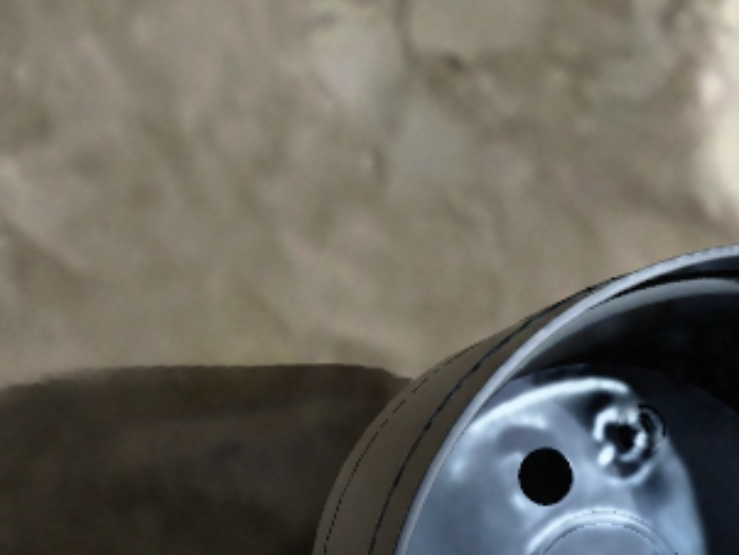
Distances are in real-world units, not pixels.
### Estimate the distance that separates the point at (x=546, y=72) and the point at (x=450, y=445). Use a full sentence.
The distance separating the point at (x=546, y=72) and the point at (x=450, y=445) is roughly 0.232 m.

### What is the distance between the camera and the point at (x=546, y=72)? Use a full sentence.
The range from the camera to the point at (x=546, y=72) is 0.376 m.

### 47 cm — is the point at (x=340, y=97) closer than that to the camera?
Yes

